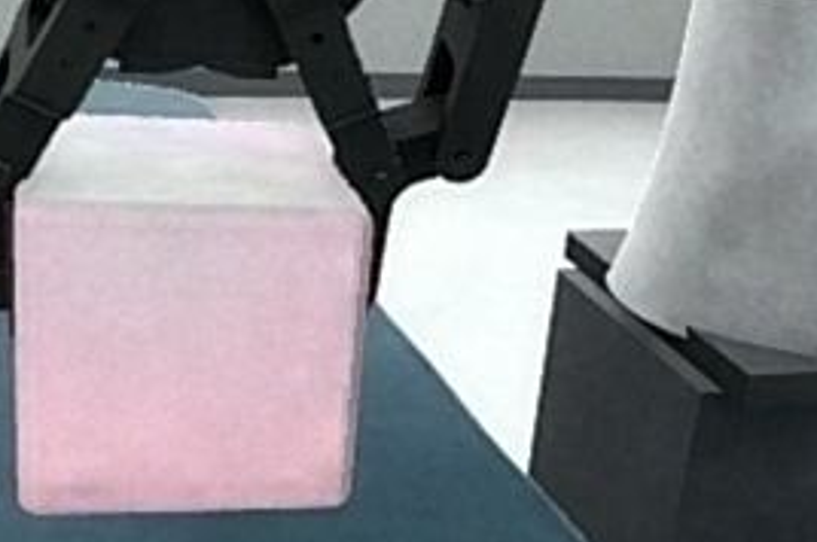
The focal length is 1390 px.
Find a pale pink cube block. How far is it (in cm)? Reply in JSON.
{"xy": [230, 330], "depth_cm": 28.4}
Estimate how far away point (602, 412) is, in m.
0.627
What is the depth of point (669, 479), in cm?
57.2
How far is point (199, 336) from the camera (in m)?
0.283
